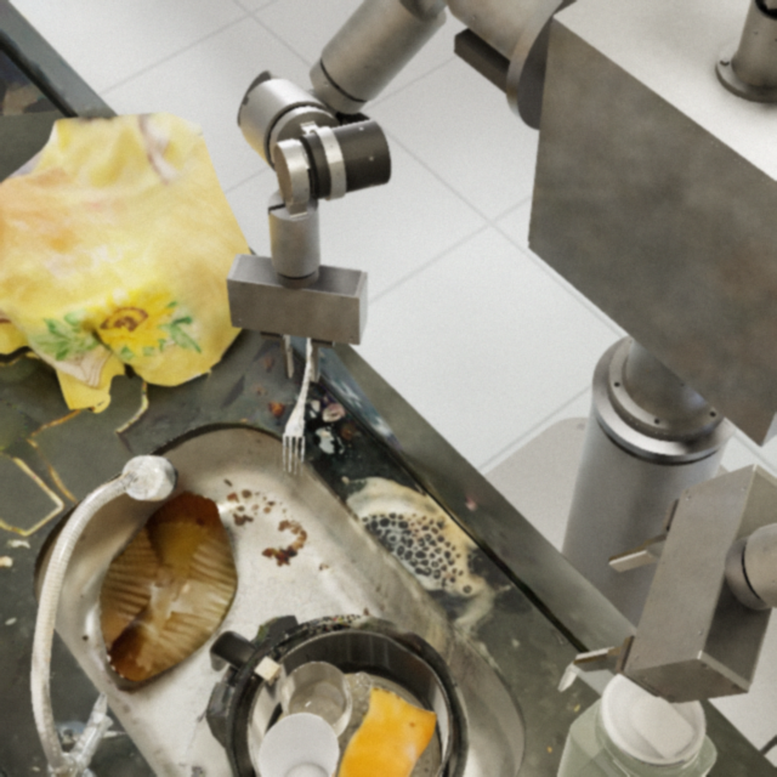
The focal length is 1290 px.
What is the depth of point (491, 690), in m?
1.397
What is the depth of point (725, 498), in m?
0.852
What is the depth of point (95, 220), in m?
1.506
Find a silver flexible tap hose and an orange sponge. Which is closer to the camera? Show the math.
Silver flexible tap hose: pixel (143, 476), depth ≈ 123.5 cm
Orange sponge: pixel (395, 727), depth ≈ 138.1 cm
Compare the depths: 123.5 < 138.1
Closer to the camera: silver flexible tap hose
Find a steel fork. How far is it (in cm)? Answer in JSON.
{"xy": [298, 414], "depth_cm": 150.8}
